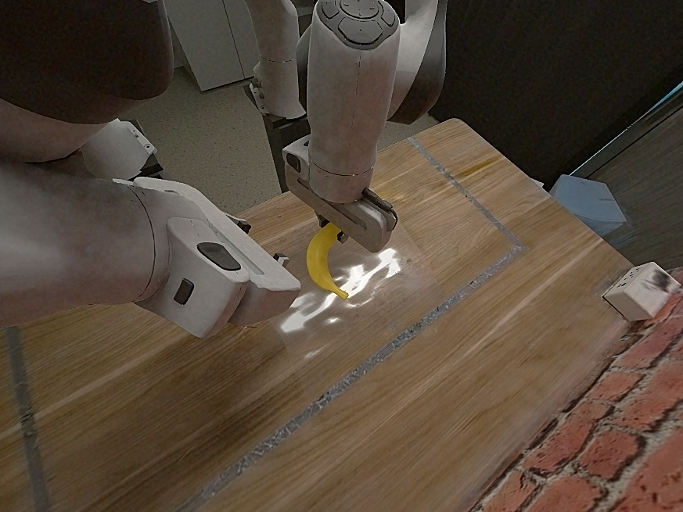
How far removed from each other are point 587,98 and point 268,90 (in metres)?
1.743

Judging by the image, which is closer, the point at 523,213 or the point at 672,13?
the point at 523,213

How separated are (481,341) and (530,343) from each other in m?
0.109

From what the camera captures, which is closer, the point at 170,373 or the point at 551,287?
the point at 170,373

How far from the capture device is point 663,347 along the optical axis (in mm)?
438

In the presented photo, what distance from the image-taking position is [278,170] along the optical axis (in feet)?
3.362

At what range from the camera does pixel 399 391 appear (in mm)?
441

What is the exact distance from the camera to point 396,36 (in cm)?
20.3

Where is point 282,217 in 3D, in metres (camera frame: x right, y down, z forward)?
(-0.148, -0.093, 0.605)

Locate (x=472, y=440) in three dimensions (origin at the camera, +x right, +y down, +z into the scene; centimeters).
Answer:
(24.1, 33.9, 41.1)

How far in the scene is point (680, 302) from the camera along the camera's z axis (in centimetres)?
52.4

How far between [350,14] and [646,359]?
73.1 centimetres

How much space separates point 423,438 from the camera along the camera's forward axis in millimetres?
409

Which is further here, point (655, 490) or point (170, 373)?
point (170, 373)

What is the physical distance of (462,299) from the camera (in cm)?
53.2

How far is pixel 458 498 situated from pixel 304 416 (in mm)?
291

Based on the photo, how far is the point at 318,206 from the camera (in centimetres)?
39.3
